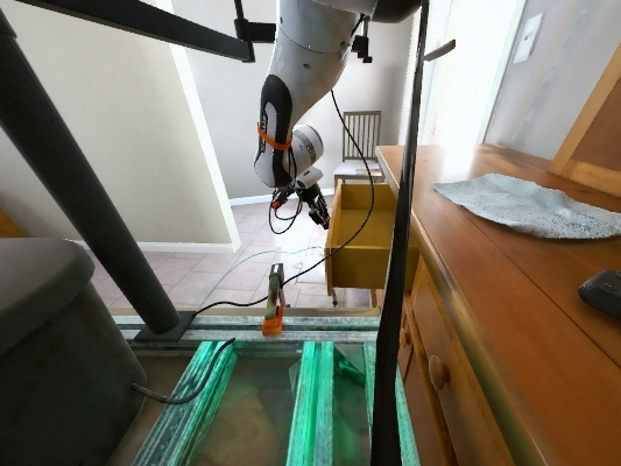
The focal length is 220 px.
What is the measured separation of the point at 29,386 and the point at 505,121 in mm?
1280

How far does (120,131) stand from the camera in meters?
1.520

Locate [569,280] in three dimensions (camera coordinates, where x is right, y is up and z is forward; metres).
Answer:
(0.276, -0.050, 0.197)

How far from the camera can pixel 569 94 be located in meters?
0.533

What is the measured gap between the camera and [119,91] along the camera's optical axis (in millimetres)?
1393

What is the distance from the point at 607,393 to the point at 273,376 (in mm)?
290

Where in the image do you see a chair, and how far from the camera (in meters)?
[374, 175], 1.984 meters

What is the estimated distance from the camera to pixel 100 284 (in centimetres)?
169.2

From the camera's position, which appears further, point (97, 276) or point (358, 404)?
point (97, 276)

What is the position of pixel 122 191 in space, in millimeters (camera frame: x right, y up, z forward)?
(-1345, 302, 1766)

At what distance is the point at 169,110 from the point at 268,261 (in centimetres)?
113.9

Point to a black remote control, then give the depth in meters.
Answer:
(618,291), 0.149 meters

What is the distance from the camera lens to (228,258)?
1824mm

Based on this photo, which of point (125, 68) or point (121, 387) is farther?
point (125, 68)

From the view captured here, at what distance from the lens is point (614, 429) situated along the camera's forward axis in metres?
0.105

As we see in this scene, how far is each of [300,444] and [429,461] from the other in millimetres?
408

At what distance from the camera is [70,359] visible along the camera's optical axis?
18.6cm

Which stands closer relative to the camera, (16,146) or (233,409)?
(16,146)

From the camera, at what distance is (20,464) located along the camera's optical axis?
0.162 m

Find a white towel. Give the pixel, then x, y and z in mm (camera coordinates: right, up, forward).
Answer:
(556, 220), at (366, 17, 277)
